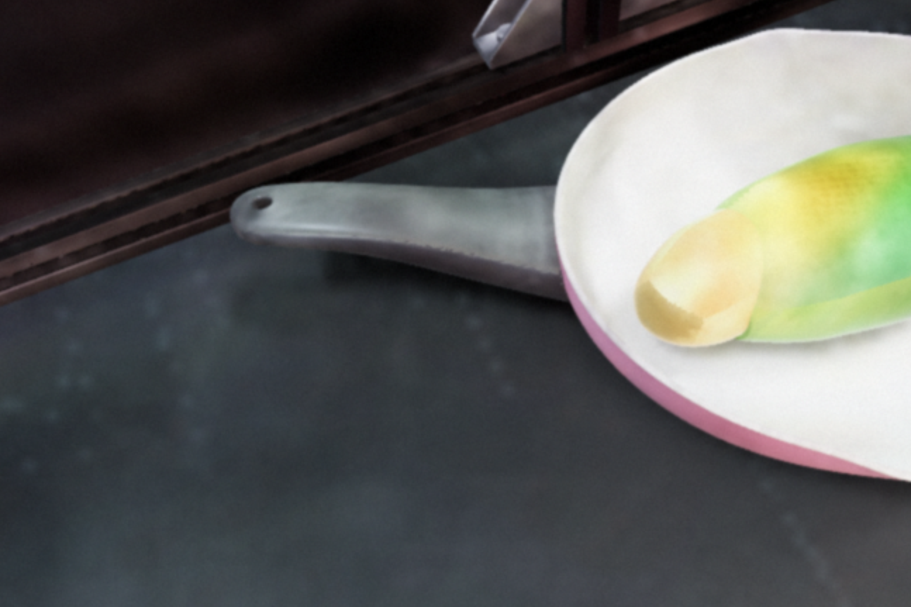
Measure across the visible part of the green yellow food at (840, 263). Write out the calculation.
Real size: about 4.0 cm
Endpoints: (814, 155), (858, 332)
Size in pixels = sqrt((858 - 814)^2 + (332 - 155)^2) = 182 px
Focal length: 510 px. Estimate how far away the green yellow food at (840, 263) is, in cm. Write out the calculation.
Distance = focal length * real size / size in pixels = 510 * 4.0 / 182 = 11.2 cm
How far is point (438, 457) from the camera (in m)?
0.130
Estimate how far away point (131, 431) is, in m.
0.152
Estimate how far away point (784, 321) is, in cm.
10.8
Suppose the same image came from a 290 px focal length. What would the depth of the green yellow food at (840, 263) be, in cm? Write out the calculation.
Distance = focal length * real size / size in pixels = 290 * 4.0 / 182 = 6.4 cm
